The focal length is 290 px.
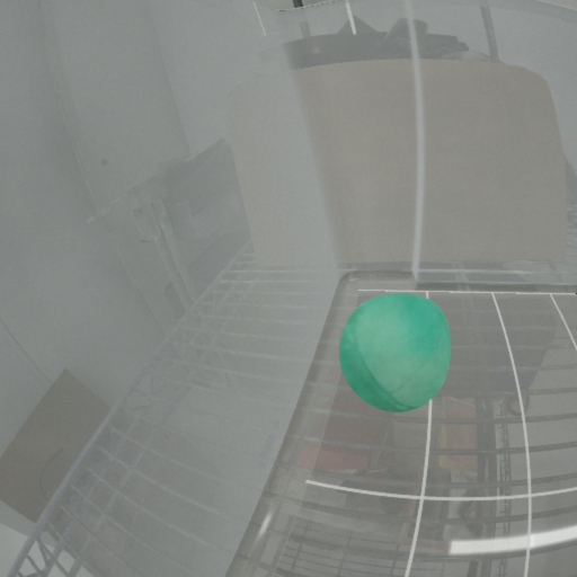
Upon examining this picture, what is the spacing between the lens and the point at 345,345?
14.1cm

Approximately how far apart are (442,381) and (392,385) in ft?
0.101

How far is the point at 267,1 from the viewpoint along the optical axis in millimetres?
596

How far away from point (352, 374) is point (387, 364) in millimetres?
20

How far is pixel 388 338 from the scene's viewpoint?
0.124 meters

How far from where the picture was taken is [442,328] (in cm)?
12.8

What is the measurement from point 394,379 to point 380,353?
1.4cm

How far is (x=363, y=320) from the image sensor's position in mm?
135

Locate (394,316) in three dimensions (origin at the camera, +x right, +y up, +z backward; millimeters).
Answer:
(49, -13, -129)

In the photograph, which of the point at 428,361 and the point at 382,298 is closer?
the point at 428,361

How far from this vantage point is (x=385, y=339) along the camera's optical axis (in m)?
0.124

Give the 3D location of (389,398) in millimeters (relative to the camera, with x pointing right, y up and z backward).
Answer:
(47, -52, -125)

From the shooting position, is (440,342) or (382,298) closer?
(440,342)

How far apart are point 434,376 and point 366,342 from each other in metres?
0.038

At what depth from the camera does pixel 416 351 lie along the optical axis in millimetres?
120

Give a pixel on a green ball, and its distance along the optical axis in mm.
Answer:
[378, 366], 124 mm

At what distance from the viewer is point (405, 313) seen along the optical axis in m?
0.129
